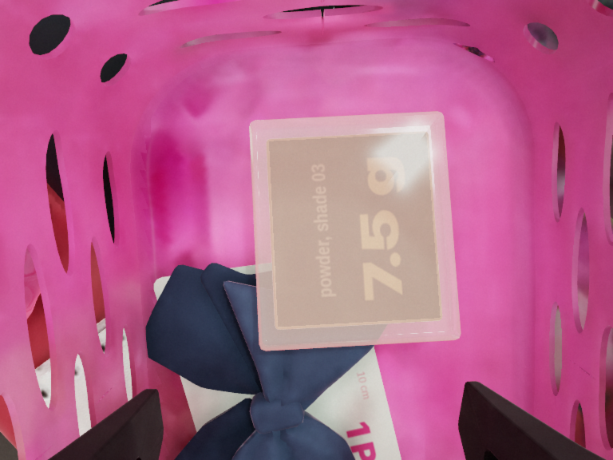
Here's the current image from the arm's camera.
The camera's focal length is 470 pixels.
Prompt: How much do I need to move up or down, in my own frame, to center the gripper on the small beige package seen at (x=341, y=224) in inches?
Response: up 1.1 in

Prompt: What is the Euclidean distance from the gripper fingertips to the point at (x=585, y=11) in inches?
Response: approx. 4.3 in

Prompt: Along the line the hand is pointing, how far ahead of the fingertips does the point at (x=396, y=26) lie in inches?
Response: approx. 2.6 in

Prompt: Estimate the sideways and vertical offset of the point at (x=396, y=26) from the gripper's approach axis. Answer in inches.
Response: right 1.1 in; up 3.3 in

